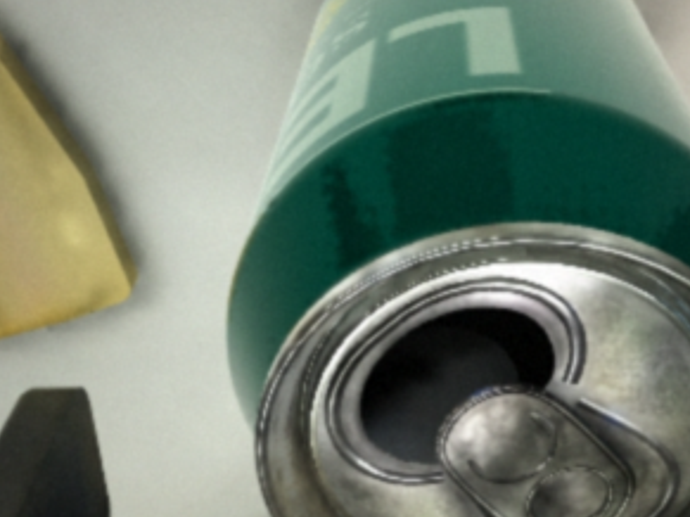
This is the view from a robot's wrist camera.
(1) Give me the difference in range between point x=53, y=105 and point x=444, y=148, the first being farther.
Solution: 12.0 cm
(2) How far is it from point x=53, y=105 over to the green soda can near x=565, y=383?
Solution: 15.1 cm
(3) How far away does point x=136, y=314 sit from the point where this was shot?
Solution: 24.6 cm
(4) How far into the scene is point x=591, y=176, counting from the camera?
Solution: 9.8 cm
(5) Compute the depth of the green soda can near x=565, y=383 in camera coordinates.
Solution: 10.4 cm
